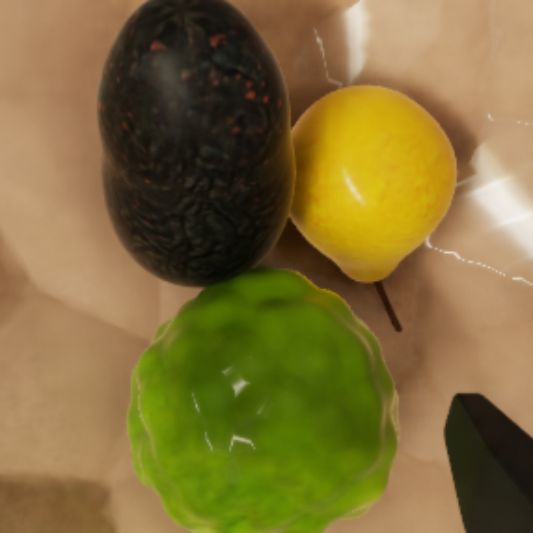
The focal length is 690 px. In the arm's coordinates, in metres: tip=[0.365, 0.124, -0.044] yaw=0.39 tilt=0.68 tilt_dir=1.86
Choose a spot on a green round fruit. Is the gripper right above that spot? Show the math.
Green round fruit: pixel (271, 438)
Spot straight below the gripper: (193, 384)
Offset right in the picture: about 0.017 m
Offset up in the picture: about -0.011 m
Picture right, in the arm's axes = (cos(yaw), sin(yaw)) = (cos(0.39), sin(0.39)) = (0.925, 0.380)
Picture up, in the arm's axes = (-sin(yaw), cos(yaw)) = (-0.380, 0.925)
Move = offset right * picture right + offset up * picture up = 0.017 * (0.925, 0.380) + (-0.011) * (-0.380, 0.925) = (0.020, -0.004) m
Target = tip + move = (0.365, 0.124) + (0.020, -0.004) = (0.385, 0.120) m
Length of the move = sqrt(0.020^2 + (-0.004)^2) = 0.02040 m
Lined up (within 0.02 m)? 0.02040 >= 0.02, so no
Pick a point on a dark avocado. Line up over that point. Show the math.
Dark avocado: pixel (226, 170)
Spot straight below the gripper: (193, 384)
Offset right in the picture: about 0.007 m
Offset up in the picture: about 0.051 m
Picture right, in the arm's axes = (cos(yaw), sin(yaw)) = (cos(0.39), sin(0.39)) = (0.925, 0.380)
Picture up, in the arm's axes = (-sin(yaw), cos(yaw)) = (-0.380, 0.925)
Move = offset right * picture right + offset up * picture up = 0.007 * (0.925, 0.380) + 0.051 * (-0.380, 0.925) = (-0.013, 0.050) m
Target = tip + move = (0.365, 0.124) + (-0.013, 0.050) = (0.352, 0.174) m
Length of the move = sqrt((-0.013)^2 + 0.050^2) = 0.052 m
Lined up already (within 0.02 m)? 0.052 >= 0.02, so no
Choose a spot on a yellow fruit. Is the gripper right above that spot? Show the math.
Yellow fruit: pixel (353, 196)
Spot straight below the gripper: (193, 384)
Offset right in the picture: about 0.046 m
Offset up in the picture: about 0.050 m
Picture right, in the arm's axes = (cos(yaw), sin(yaw)) = (cos(0.39), sin(0.39)) = (0.925, 0.380)
Picture up, in the arm's axes = (-sin(yaw), cos(yaw)) = (-0.380, 0.925)
Move = offset right * picture right + offset up * picture up = 0.046 * (0.925, 0.380) + 0.050 * (-0.380, 0.925) = (0.024, 0.064) m
Target = tip + move = (0.365, 0.124) + (0.024, 0.064) = (0.389, 0.188) m
Length of the move = sqrt(0.024^2 + 0.064^2) = 0.068 m
Lined up (within 0.02 m)? 0.068 >= 0.02, so no
